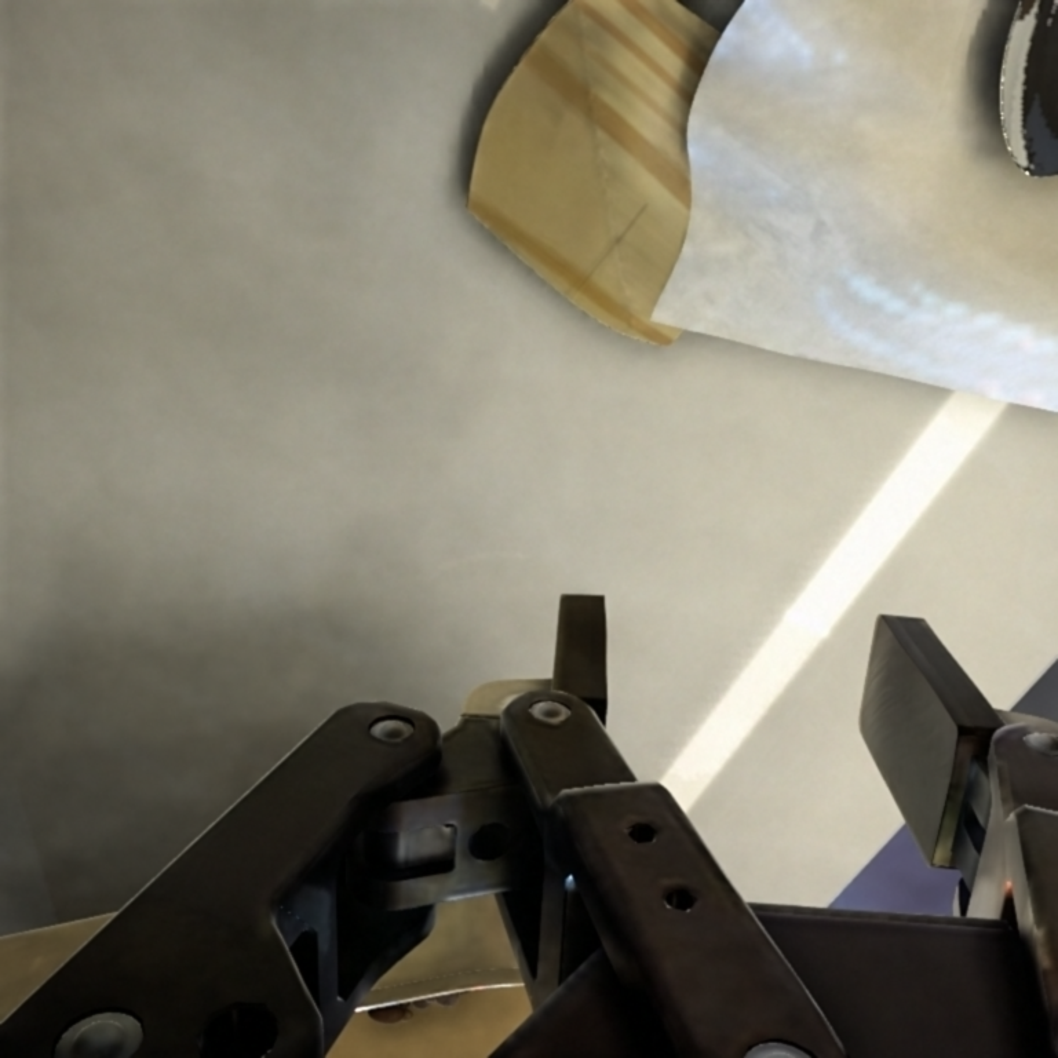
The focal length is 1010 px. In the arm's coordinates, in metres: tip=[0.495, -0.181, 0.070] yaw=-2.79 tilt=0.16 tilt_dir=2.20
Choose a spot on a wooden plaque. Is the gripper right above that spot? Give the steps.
Wooden plaque: at (615, 208)
Where the gripper would land: (661, 418)
Offset right in the picture ~ -0.016 m
Offset up in the picture ~ 0.054 m
Picture right, in the arm's axes = (cos(yaw), sin(yaw)) = (cos(-2.79), sin(-2.79)) = (-0.939, -0.344)
Picture up, in the arm's axes = (-sin(yaw), cos(yaw)) = (0.344, -0.939)
Move = offset right * picture right + offset up * picture up = -0.016 * (-0.939, -0.344) + 0.054 * (0.344, -0.939) = (0.034, -0.045) m
Target = tip + move = (0.495, -0.181) + (0.034, -0.045) = (0.529, -0.226) m
Distance to move = sqrt(0.034**2 + (-0.045)**2) = 0.056 m
Lined up (within 0.02 m)? 0.056 >= 0.02, so no
